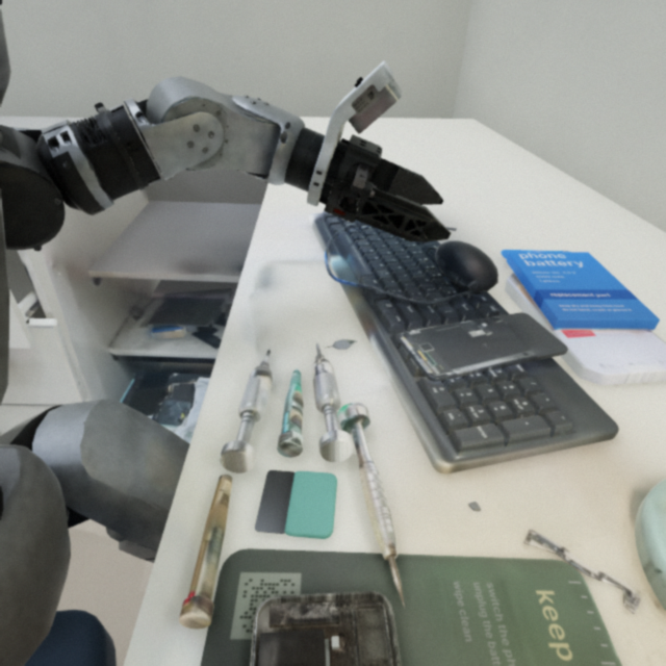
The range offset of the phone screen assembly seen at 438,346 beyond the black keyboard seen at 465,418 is 5.4 centimetres.
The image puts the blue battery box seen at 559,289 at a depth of 46.3 centimetres.
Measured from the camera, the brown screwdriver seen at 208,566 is 24.5 centimetres away.
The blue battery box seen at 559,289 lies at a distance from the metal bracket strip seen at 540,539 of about 27.5 centimetres.
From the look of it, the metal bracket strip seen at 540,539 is 27.3 centimetres from the camera.
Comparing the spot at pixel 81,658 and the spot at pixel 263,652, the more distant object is the spot at pixel 81,658.
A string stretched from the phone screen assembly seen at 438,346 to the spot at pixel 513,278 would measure 17.8 centimetres.
